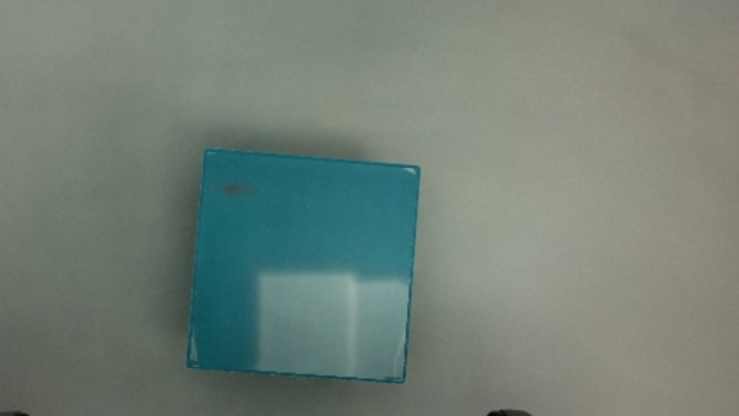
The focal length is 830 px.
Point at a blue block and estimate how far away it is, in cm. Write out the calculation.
Location: (316, 260)
Edges: (295, 376), (311, 156)
Apparent span = sqrt((311 - 295)^2 + (376 - 156)^2) = 221 px
Real span ≈ 3.9 cm
Distance from the camera = focal length * real span / apparent span = 830 * 3.9 / 221 = 14.6 cm
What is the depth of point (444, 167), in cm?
18.9
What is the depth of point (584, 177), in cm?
19.1
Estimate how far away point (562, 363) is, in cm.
18.9
